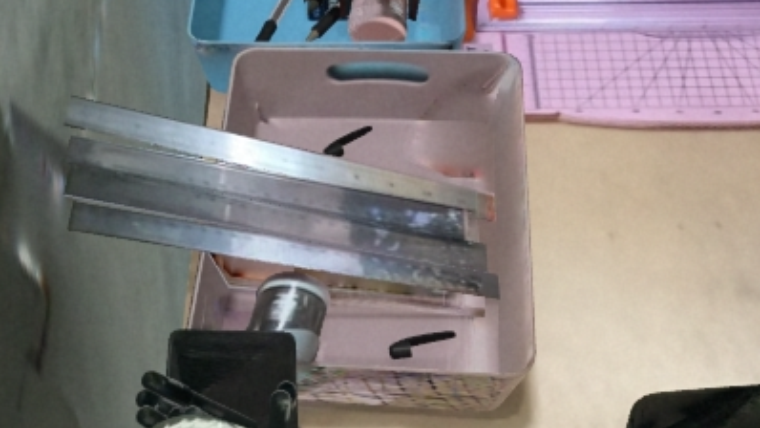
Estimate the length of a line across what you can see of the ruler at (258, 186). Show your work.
Real size ≈ 30.5 cm
Edges: (66, 151), (477, 226)
Size in pixels = √((477 - 66)² + (226 - 151)²) = 418 px
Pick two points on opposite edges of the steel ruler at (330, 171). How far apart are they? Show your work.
Real size ≈ 32.8 cm
Edges: (67, 110), (494, 209)
Size in pixels = √((494 - 67)² + (209 - 110)²) = 438 px
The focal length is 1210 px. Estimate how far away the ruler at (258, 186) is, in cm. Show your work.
Depth = focal length × real size / size in pixels = 1210 × 30.5 / 418 = 88.3 cm
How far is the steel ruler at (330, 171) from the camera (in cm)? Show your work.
Depth = focal length × real size / size in pixels = 1210 × 32.8 / 438 = 90.6 cm
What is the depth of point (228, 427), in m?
0.67
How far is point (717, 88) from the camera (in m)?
0.97
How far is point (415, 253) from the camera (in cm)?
86.6
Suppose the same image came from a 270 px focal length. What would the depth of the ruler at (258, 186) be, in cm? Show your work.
Depth = focal length × real size / size in pixels = 270 × 30.5 / 418 = 19.7 cm
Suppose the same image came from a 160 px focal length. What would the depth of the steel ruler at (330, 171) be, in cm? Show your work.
Depth = focal length × real size / size in pixels = 160 × 32.8 / 438 = 12.0 cm
